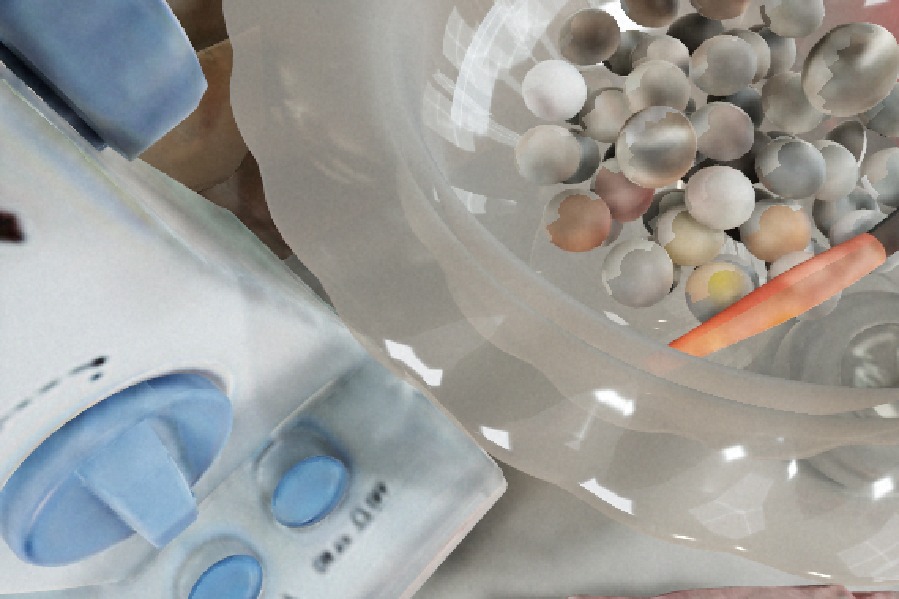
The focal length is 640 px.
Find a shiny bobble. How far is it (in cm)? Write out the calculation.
Pixel: (644, 136)
Edges: (615, 146), (696, 146)
Span in the image = 696 - 615 = 81 px
Real span: about 1.7 cm
Distance = focal length * real span / span in the image = 640 * 1.7 / 81 = 13.4 cm
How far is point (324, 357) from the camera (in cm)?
16.5
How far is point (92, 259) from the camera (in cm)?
8.7
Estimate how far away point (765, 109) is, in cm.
16.3
